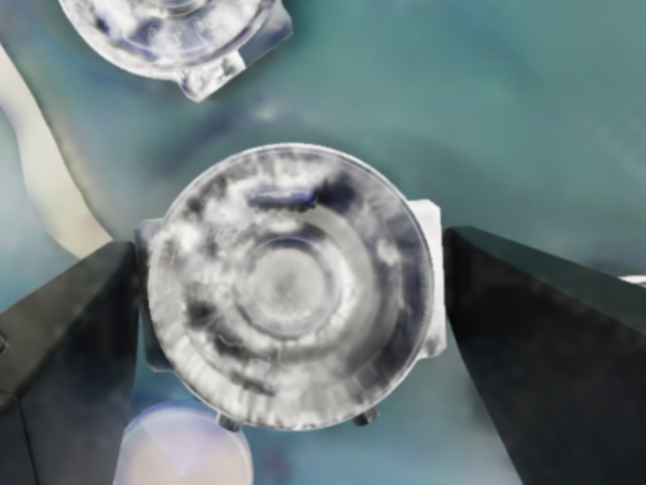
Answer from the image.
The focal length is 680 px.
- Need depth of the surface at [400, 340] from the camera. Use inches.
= 4.4
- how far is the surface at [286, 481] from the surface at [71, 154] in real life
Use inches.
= 3.3
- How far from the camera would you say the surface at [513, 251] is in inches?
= 3.8
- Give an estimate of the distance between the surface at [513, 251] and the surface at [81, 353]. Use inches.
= 2.3
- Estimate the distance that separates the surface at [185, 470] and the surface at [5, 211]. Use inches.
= 2.6
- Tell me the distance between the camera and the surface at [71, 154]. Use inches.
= 5.4
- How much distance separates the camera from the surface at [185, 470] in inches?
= 5.4
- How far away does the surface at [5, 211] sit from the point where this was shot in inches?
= 5.3
